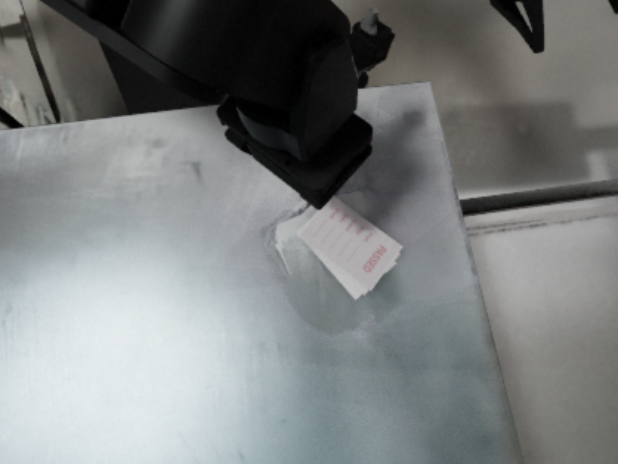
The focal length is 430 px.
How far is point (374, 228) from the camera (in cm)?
44.9
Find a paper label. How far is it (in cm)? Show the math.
Position in the image: (357, 251)
Opposite edges: (316, 215), (385, 267)
Span in the image = sqrt((385 - 316)**2 + (267 - 215)**2) = 86 px
Actual span ~ 8.9 cm
Distance = focal length * actual span / span in the image = 430 * 8.9 / 86 = 44.5 cm
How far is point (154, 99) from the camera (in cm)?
109.5
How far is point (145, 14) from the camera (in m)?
0.164
